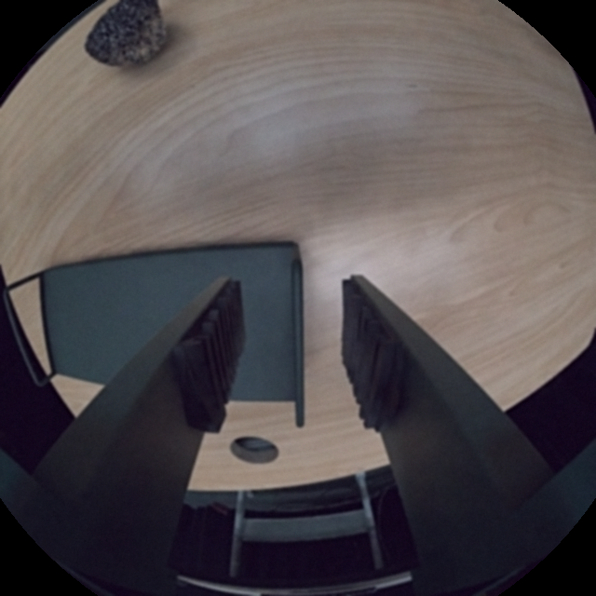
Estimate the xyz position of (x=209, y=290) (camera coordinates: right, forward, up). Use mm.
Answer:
(-25, 67, 2)

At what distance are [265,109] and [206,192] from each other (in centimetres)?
6.5

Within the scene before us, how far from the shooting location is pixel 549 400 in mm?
772

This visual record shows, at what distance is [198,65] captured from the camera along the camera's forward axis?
10.5 cm

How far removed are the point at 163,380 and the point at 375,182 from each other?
0.15 meters

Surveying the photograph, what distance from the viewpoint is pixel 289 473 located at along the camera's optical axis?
0.23 metres

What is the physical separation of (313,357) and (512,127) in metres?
0.26

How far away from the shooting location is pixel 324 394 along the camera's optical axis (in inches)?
7.38

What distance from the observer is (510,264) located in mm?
154

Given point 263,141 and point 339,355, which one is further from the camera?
point 339,355

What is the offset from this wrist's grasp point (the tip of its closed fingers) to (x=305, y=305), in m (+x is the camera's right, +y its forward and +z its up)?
(0.007, 0.079, -0.001)

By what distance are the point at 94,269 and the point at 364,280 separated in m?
0.18

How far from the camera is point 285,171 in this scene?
0.441ft

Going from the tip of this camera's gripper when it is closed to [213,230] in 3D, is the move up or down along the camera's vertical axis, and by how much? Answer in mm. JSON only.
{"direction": "up", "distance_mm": 47}

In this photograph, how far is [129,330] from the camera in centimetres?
14.0

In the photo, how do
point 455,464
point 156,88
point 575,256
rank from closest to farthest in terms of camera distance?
1. point 455,464
2. point 156,88
3. point 575,256

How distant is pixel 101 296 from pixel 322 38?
238 millimetres

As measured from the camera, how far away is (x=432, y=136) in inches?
4.92

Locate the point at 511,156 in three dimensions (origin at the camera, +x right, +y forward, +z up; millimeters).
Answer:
(175, 124, 116)

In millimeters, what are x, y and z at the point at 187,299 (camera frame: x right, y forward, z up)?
(-66, 139, -1)

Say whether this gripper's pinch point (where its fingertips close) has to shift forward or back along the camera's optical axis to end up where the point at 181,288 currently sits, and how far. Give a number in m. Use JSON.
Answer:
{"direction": "forward", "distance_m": 0.055}

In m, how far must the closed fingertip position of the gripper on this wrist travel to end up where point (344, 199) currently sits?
0.09

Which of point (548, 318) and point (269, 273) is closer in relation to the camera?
point (269, 273)

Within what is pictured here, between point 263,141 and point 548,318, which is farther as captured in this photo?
point 548,318

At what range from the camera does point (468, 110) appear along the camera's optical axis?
115 mm

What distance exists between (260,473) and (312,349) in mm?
177

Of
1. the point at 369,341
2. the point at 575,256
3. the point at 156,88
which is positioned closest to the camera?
the point at 369,341
